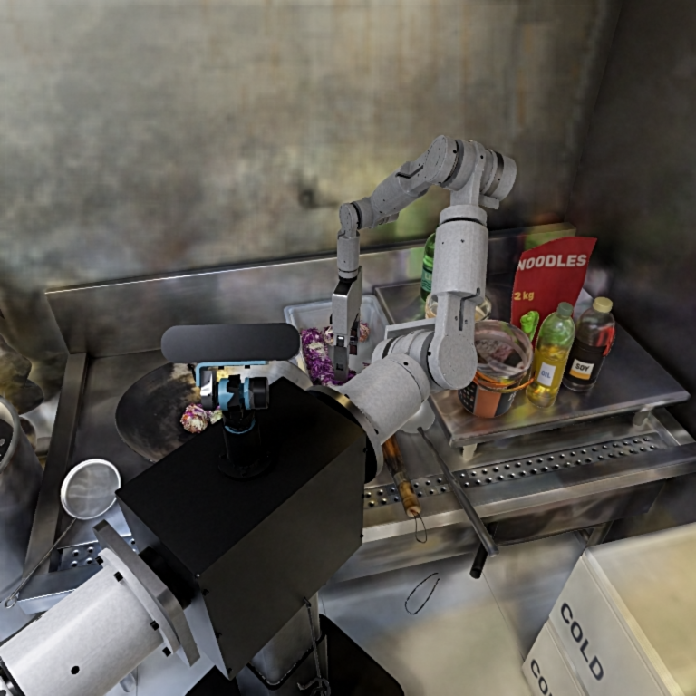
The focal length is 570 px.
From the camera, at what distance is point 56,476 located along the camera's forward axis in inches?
52.95

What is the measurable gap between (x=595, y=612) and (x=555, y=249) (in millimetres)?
847

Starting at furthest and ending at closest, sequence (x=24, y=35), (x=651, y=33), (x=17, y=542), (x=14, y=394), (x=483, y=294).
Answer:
(x=14, y=394) → (x=651, y=33) → (x=17, y=542) → (x=24, y=35) → (x=483, y=294)

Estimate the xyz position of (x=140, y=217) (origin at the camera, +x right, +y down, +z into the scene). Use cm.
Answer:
(-55.0, -34.6, 150.7)

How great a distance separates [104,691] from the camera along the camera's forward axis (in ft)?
2.036

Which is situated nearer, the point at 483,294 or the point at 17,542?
the point at 483,294

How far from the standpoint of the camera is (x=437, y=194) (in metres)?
1.692

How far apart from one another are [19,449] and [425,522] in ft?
3.022

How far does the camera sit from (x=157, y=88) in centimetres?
132.7

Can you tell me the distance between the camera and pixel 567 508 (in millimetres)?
1529

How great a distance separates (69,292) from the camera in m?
1.563

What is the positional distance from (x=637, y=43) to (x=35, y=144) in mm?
1503

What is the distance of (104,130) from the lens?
135.4 cm

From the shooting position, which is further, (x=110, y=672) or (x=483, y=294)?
(x=483, y=294)

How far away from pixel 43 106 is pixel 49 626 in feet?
3.764

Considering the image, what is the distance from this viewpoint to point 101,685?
2.009 ft

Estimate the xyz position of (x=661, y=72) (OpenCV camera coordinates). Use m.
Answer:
(0.765, -0.672, 1.392)
